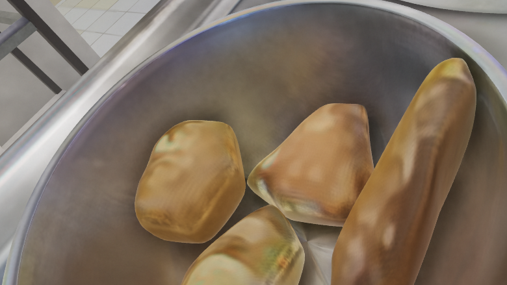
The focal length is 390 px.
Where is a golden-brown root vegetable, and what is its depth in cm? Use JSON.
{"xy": [173, 204], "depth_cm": 15.6}
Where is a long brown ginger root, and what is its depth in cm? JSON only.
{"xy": [422, 163], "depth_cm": 11.9}
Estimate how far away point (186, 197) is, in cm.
15.9
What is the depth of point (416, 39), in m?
0.155
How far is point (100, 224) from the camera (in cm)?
16.5
